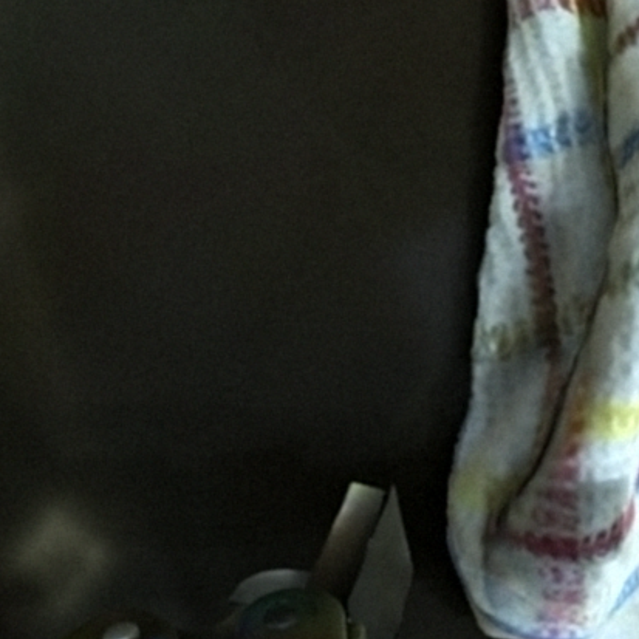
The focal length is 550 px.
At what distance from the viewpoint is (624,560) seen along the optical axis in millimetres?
96

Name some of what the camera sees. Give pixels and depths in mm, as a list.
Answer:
- white checkered cloth [635, 206]: 88 mm

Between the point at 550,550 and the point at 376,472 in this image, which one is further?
the point at 376,472

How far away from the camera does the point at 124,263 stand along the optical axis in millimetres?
144

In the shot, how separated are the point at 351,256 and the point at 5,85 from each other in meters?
0.129

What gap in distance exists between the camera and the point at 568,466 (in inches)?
3.63

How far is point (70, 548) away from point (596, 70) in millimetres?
196

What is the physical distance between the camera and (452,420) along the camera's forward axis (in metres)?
0.133

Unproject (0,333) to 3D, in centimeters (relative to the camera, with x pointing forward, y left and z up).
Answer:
(15.0, 9.8, -0.2)

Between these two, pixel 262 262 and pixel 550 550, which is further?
pixel 262 262

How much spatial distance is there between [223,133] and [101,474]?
0.097m

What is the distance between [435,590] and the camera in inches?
5.27

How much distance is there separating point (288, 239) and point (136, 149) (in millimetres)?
52

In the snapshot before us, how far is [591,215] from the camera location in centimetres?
11.1

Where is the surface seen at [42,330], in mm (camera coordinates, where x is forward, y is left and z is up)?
(148, 81, -2)

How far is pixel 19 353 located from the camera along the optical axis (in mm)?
149

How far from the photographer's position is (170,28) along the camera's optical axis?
0.143 m
